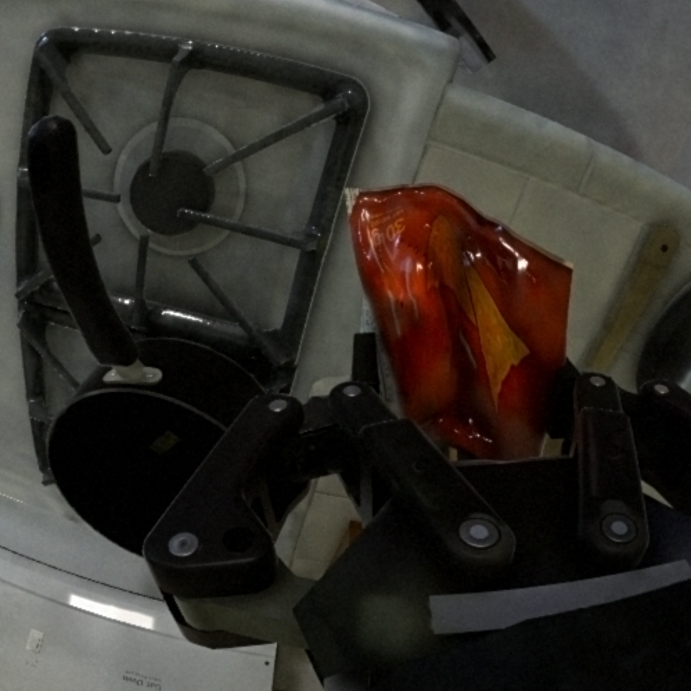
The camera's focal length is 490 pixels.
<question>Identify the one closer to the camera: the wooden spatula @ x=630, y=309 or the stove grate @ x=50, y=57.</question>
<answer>Should be the stove grate.</answer>
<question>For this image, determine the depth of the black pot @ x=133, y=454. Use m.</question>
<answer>Approximately 0.42 meters.</answer>
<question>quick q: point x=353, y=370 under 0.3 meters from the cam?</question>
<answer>yes</answer>
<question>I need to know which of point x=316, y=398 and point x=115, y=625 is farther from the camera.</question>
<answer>Point x=115, y=625 is further.</answer>
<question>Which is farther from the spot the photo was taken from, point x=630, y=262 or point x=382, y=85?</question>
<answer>Point x=630, y=262 is further away.</answer>
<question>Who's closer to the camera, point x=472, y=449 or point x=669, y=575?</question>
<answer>The nearer one is point x=669, y=575.</answer>
